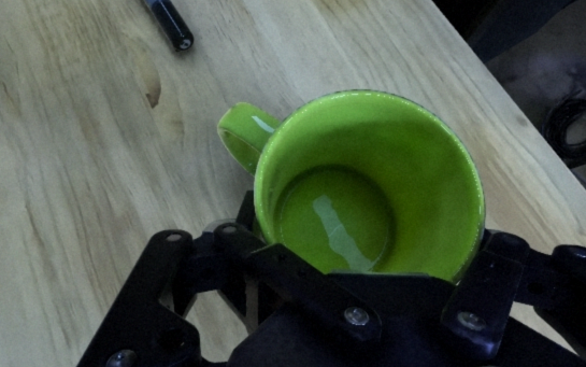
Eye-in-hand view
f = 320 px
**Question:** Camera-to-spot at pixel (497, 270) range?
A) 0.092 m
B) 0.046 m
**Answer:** A) 0.092 m

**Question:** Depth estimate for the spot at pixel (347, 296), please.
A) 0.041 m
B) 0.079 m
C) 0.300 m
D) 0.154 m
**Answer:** B) 0.079 m

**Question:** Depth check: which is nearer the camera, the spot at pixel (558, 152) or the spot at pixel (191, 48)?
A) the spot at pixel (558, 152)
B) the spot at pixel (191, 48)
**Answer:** B) the spot at pixel (191, 48)

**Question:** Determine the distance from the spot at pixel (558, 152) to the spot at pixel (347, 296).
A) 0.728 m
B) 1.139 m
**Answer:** B) 1.139 m

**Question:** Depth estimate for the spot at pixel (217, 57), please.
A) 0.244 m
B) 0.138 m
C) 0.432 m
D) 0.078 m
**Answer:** A) 0.244 m

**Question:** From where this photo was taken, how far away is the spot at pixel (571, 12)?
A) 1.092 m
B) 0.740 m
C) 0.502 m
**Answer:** A) 1.092 m

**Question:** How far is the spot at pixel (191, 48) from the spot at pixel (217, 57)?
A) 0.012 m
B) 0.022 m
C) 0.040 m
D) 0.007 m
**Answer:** B) 0.022 m

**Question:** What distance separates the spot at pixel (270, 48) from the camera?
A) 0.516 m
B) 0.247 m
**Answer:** B) 0.247 m

